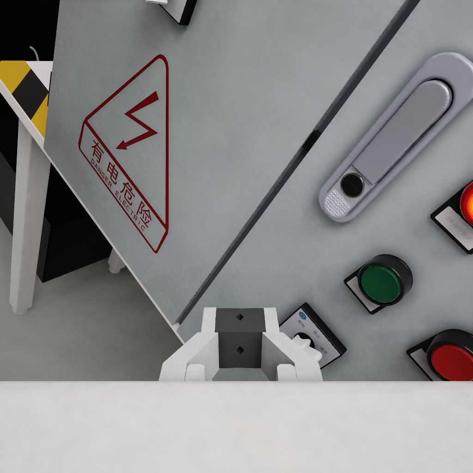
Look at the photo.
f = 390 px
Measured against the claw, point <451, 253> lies right.
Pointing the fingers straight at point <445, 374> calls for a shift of 0.128 metres to the right and 0.081 metres down.
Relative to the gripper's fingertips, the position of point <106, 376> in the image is lower.
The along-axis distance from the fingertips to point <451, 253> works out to 0.073 metres.
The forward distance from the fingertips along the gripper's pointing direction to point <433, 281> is 0.076 metres.
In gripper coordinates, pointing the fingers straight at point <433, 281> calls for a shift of 0.122 metres to the right and 0.031 metres down.
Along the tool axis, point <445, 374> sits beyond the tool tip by 0.048 metres.
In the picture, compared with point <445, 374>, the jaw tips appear higher.
